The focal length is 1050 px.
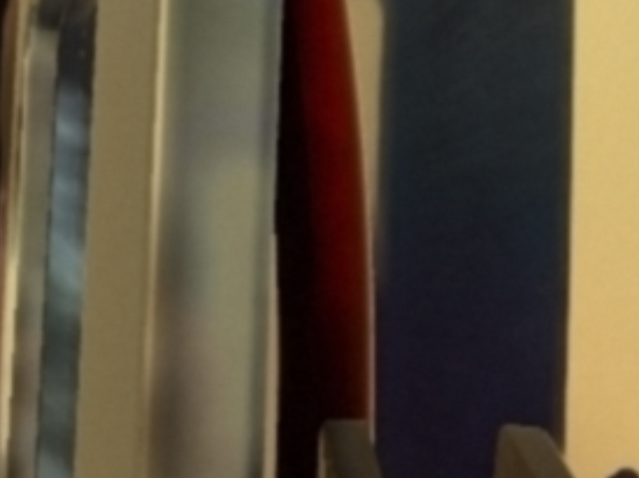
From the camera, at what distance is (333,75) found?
0.632 ft

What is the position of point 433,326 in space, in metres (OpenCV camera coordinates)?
(0.025, 0.019, 0.233)

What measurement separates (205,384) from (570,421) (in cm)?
7.4

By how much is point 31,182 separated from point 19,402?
76 millimetres

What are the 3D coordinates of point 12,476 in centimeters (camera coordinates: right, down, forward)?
(-10.4, 8.1, 34.7)

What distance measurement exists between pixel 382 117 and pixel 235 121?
4.10 inches

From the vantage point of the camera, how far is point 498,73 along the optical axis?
22.2cm

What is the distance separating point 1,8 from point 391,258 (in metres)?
0.264

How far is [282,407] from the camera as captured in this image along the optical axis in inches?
7.60

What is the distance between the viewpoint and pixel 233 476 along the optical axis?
0.155 m

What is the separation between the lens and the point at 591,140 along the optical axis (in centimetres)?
19.6

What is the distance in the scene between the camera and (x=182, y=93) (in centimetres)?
15.8

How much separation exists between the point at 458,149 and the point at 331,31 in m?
0.051

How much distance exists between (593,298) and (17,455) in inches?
8.95

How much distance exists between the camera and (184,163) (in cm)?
15.7

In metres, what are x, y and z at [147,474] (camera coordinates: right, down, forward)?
(-0.025, 0.035, 0.151)

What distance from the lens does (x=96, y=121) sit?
0.676 feet

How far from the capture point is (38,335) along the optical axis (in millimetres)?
355
